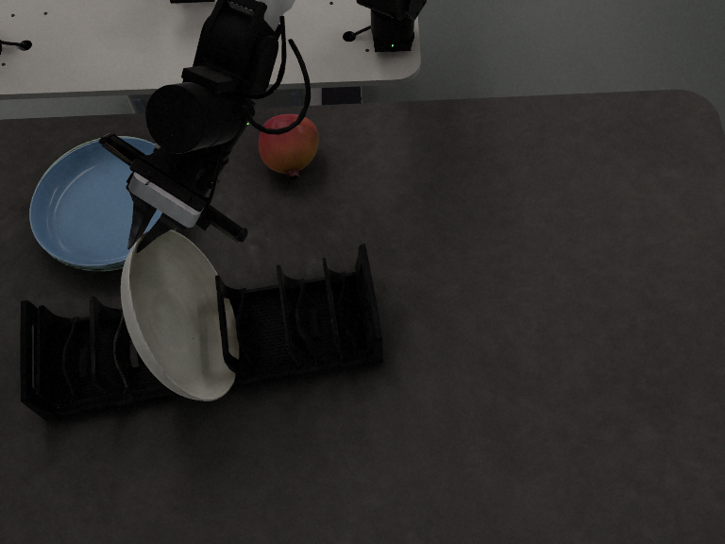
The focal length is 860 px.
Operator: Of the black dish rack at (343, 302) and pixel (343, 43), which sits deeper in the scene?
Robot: pixel (343, 43)
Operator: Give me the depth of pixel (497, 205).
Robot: 1.097 m
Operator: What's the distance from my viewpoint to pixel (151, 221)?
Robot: 1.080 m
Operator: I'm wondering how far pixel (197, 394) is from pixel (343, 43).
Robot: 0.565 m
